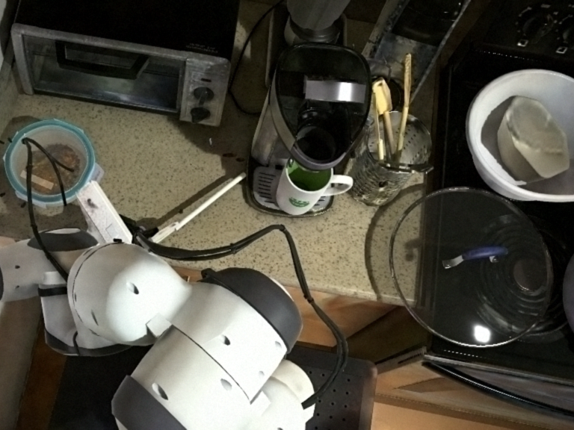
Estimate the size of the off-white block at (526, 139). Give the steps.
Real size ≈ 14.5 cm
Opposite edges: (505, 112), (555, 174)
Apparent size = √((555 - 505)² + (174 - 112)²) = 80 px
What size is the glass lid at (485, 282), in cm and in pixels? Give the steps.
Real size ≈ 30.6 cm
Opposite edges: (409, 206), (532, 329)
Apparent size = √((532 - 409)² + (329 - 206)²) = 174 px
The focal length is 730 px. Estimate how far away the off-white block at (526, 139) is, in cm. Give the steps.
Distance from the camera = focal length · real size / apparent size = 730 · 14.5 / 80 = 132.3 cm
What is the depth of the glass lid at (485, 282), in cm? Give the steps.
Distance from the camera = focal length · real size / apparent size = 730 · 30.6 / 174 = 128.4 cm
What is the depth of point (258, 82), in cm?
151.3
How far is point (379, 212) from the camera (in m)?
1.438
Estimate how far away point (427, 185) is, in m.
1.471
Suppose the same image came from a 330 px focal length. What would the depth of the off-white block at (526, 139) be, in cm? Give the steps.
Distance from the camera = focal length · real size / apparent size = 330 · 14.5 / 80 = 59.8 cm
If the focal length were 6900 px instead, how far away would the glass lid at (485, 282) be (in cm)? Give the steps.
Distance from the camera = focal length · real size / apparent size = 6900 · 30.6 / 174 = 1213.4 cm
